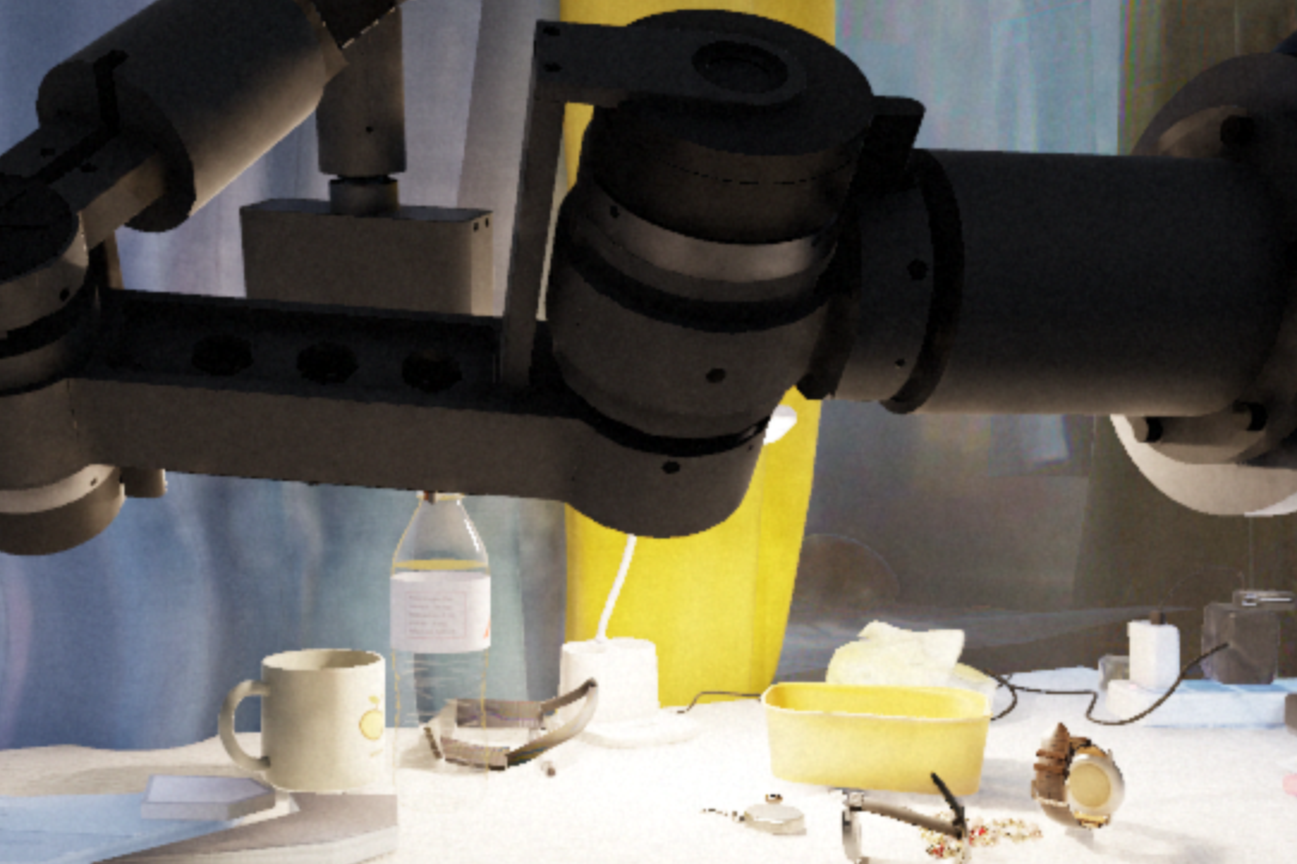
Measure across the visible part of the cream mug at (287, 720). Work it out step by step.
Physical span ≈ 11.6 cm
Opposite edges: (218, 720), (385, 720)
Span in the image = 385 − 218 = 167 px
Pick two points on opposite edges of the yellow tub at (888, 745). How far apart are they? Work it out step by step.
Physical span ≈ 15.0 cm
Opposite edges: (766, 729), (985, 743)
Span in the image = √((985 − 766)² + (743 − 729)²) = 219 px
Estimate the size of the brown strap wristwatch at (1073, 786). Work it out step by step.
Physical span ≈ 5.7 cm
Opposite edges: (1056, 823), (1095, 744)
Span in the image = √((1095 − 1056)² + (823 − 744)²) = 88 px
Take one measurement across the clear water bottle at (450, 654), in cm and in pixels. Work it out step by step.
Physical span ≈ 6.2 cm
Opposite edges: (392, 654), (487, 654)
Span in the image = 487 − 392 = 95 px
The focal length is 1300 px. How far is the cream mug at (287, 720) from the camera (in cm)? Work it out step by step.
Distance = focal length × physical span ÷ span in the image = 1300 × 11.6 ÷ 167 = 90.3 cm
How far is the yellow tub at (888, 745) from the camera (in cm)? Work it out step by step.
Distance = focal length × physical span ÷ span in the image = 1300 × 15.0 ÷ 219 = 89.0 cm
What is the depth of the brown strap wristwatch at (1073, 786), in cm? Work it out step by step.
Distance = focal length × physical span ÷ span in the image = 1300 × 5.7 ÷ 88 = 84.2 cm
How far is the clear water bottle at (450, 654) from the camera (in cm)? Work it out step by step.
Distance = focal length × physical span ÷ span in the image = 1300 × 6.2 ÷ 95 = 84.8 cm
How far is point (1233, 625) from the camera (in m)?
1.132
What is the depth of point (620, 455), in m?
0.462
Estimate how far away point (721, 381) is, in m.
0.422
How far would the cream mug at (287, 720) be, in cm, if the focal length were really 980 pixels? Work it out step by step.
Distance = focal length × physical span ÷ span in the image = 980 × 11.6 ÷ 167 = 68.1 cm
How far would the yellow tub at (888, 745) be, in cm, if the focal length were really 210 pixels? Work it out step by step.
Distance = focal length × physical span ÷ span in the image = 210 × 15.0 ÷ 219 = 14.4 cm
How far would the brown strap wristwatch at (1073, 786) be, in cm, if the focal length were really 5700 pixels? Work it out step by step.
Distance = focal length × physical span ÷ span in the image = 5700 × 5.7 ÷ 88 = 369.2 cm
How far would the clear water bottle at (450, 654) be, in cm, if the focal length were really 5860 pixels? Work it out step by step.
Distance = focal length × physical span ÷ span in the image = 5860 × 6.2 ÷ 95 = 382.4 cm
